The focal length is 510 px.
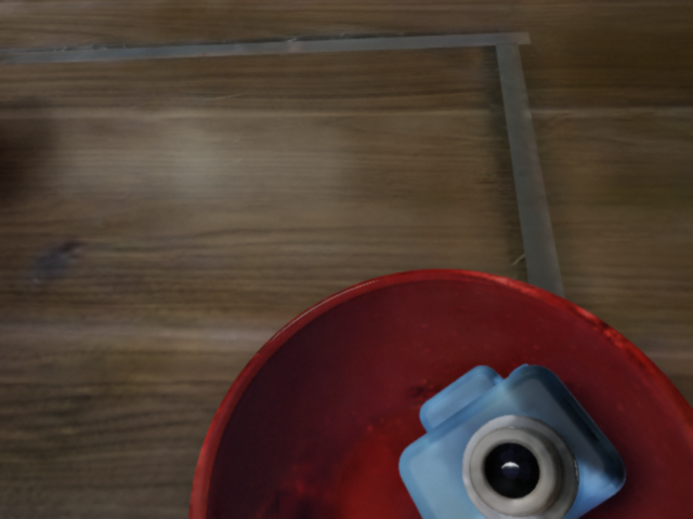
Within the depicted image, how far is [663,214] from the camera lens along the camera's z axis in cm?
27.7

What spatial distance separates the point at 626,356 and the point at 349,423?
0.357ft

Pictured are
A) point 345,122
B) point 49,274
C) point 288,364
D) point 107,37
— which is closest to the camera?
point 288,364

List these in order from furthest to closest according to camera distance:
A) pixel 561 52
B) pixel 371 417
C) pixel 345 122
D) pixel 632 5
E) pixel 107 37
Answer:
pixel 107 37
pixel 632 5
pixel 561 52
pixel 345 122
pixel 371 417

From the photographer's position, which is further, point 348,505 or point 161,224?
point 161,224

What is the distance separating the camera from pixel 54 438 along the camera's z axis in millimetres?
232

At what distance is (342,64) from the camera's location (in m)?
0.384

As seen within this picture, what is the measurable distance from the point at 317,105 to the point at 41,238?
19.6 centimetres

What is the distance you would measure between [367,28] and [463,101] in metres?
0.119

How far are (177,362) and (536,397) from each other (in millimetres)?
167

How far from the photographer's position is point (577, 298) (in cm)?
25.1

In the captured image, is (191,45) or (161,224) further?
(191,45)

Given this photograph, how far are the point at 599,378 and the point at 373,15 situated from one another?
1.140 ft

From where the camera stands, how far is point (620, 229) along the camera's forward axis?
27.3cm

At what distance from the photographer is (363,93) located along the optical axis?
0.361 m

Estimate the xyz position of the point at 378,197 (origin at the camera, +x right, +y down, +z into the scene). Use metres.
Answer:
(0.019, -0.037, 0.302)

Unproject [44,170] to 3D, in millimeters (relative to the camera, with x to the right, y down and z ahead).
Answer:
(-203, -60, 342)

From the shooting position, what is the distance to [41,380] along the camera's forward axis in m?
0.250

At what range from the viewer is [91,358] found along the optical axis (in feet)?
0.834

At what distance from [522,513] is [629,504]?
2.30 inches

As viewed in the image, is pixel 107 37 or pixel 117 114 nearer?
pixel 117 114

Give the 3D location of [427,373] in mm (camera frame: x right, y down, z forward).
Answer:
(35, 49, 219)

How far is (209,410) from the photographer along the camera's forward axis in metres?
0.233
